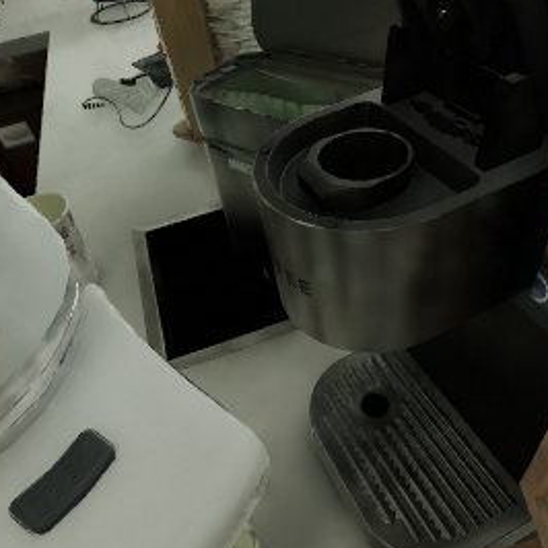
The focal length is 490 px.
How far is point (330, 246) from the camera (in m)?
0.221
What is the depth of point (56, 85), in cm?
113.9
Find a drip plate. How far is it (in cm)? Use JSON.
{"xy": [367, 439], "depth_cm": 41.8}
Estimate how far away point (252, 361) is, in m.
0.537
